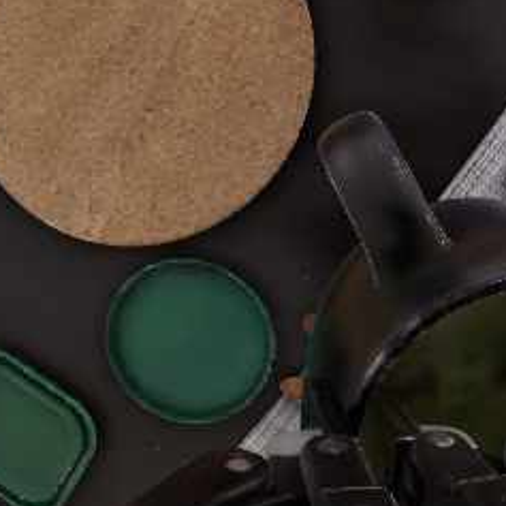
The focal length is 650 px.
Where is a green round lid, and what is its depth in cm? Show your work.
Pixel: (191, 359)
Opposite edges: (104, 339), (274, 339)
Size in the image = 274 − 104 = 170 px
True size ≈ 8.9 cm
Distance = focal length × true size / size in the image = 650 × 8.9 / 170 = 34.0 cm
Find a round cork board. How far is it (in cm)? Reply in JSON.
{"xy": [174, 120], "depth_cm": 30.4}
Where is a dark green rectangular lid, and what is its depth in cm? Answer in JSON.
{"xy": [37, 449], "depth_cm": 36.1}
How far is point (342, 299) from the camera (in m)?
0.171
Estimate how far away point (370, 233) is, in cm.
15.0
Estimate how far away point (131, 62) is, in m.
0.303
